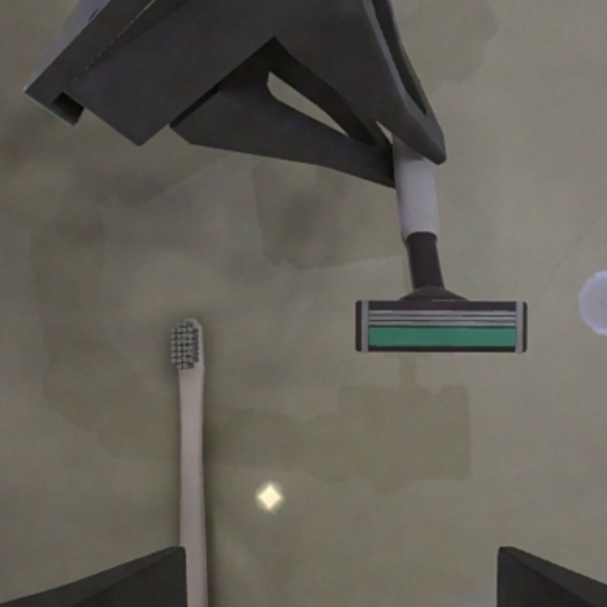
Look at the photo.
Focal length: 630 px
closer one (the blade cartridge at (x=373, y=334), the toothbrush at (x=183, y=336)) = The blade cartridge.
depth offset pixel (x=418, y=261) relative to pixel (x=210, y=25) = 2.5 cm.
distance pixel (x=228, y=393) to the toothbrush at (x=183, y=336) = 3.2 cm.
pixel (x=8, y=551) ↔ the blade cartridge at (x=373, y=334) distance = 22.8 cm.
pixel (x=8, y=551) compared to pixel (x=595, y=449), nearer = Pixel (x=595, y=449).
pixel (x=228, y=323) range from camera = 28.1 cm.
